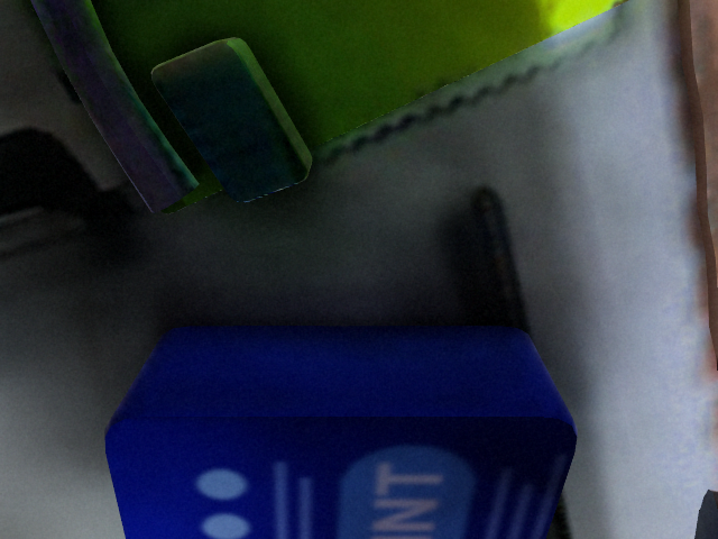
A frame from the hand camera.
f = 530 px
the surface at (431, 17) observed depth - 7 cm.
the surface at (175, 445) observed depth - 8 cm.
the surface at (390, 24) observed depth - 7 cm.
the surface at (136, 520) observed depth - 8 cm.
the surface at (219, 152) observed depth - 7 cm.
